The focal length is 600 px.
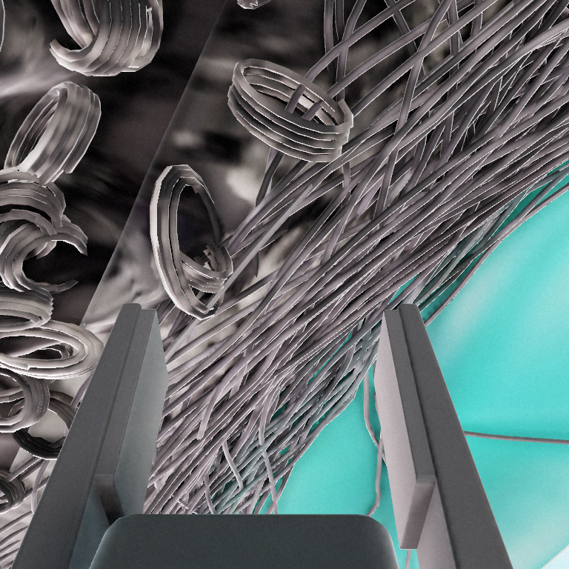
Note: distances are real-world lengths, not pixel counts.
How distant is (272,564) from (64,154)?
198 millimetres

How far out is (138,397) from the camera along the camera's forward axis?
11.0 centimetres

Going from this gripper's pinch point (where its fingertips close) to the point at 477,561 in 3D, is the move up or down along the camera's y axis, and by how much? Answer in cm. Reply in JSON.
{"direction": "down", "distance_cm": 2.5}

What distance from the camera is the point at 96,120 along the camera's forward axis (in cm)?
21.4

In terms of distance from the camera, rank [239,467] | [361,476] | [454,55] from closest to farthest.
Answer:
[454,55], [239,467], [361,476]

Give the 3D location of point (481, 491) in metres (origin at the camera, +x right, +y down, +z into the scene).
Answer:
(0.030, 0.031, 0.091)

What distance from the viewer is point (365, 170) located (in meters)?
0.258

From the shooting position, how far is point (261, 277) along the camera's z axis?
0.284 meters

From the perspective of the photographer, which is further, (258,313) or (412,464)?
(258,313)

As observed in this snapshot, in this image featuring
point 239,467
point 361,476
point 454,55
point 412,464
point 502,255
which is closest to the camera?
point 412,464

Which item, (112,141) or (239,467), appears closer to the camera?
(112,141)

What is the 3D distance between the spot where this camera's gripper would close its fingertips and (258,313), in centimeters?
14.8

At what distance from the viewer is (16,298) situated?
24.1cm

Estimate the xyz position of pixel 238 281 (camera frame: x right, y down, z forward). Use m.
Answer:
(-0.022, -0.001, 0.285)

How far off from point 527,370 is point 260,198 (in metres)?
0.259

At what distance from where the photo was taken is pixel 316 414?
0.416 meters

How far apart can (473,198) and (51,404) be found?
0.238 meters

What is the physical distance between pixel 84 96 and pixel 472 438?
0.367 m

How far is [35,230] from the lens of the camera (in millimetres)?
230

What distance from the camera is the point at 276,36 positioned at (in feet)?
0.827

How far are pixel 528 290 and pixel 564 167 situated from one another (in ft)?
0.293

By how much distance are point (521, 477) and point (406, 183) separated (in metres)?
0.317

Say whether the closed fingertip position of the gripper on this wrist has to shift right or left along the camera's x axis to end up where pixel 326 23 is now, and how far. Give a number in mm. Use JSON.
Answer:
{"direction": "right", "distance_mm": 20}

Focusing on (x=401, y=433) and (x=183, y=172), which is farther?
(x=183, y=172)

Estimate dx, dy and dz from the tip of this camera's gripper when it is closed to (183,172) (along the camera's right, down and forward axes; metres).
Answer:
(-0.040, -0.061, 0.123)

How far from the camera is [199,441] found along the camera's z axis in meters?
0.349

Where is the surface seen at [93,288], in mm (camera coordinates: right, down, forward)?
(-85, 2, 267)
